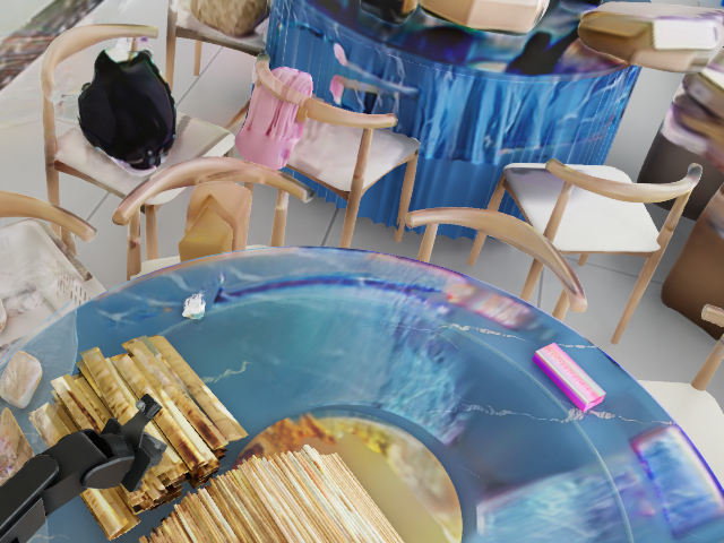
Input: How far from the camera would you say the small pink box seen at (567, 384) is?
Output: ~1.72m
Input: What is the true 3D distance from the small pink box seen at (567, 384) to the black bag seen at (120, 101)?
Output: ~1.53m
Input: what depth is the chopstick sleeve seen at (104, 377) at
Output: ~1.46m
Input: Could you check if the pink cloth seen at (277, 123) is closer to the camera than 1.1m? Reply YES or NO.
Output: NO
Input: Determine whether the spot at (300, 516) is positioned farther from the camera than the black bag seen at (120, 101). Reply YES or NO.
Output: NO
